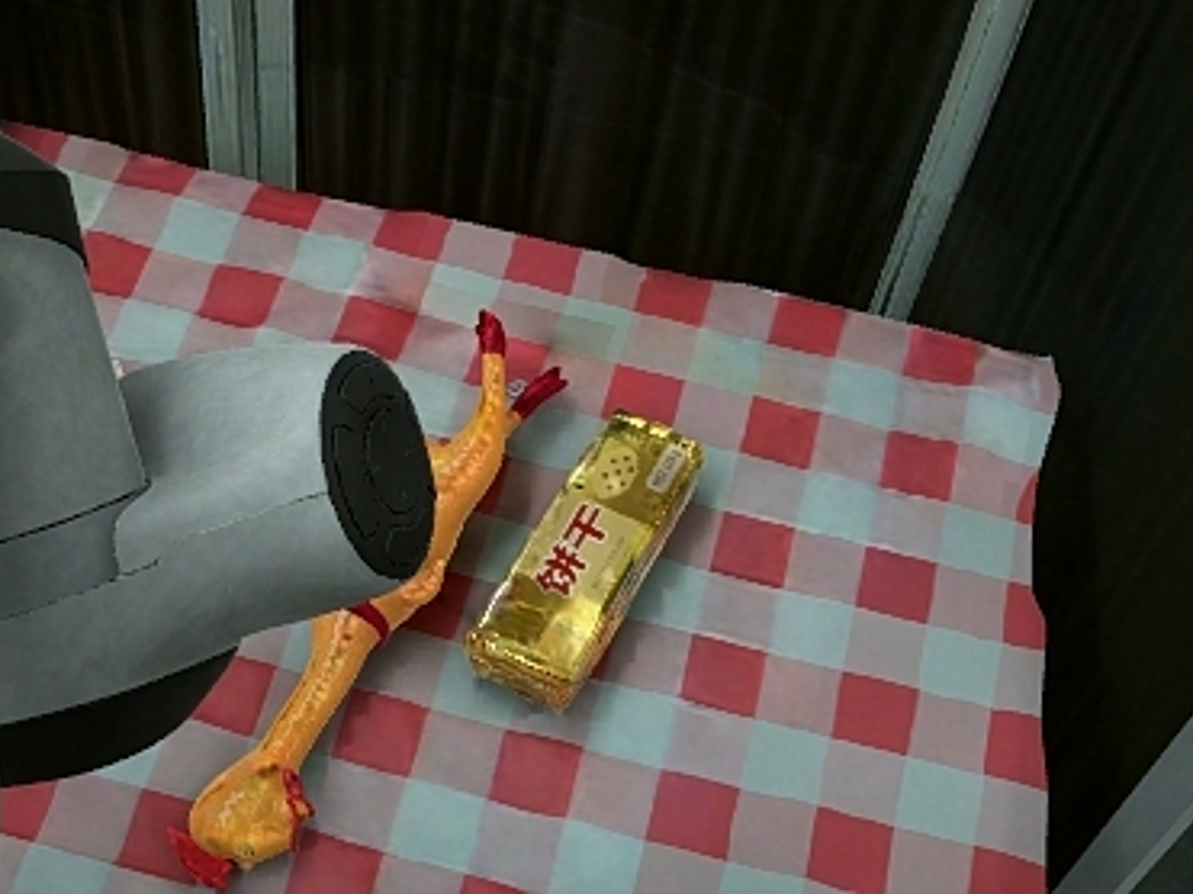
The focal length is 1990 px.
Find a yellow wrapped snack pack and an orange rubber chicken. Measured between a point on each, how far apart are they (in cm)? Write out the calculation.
Yellow wrapped snack pack: at (554, 606), depth: about 100.6 cm
Orange rubber chicken: at (258, 799), depth: about 94.1 cm
Gap in the image plane: about 16.1 cm
Depth gap = 100.6 - 94.1 = 6.5 cm
Straight-line distance = sqrt(gap in the image plane^2 + depth gap^2) = sqrt(16.1^2 + 6.5^2) = 17.4 cm
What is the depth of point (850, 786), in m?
1.018
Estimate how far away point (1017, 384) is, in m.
1.180
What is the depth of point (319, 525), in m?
0.555
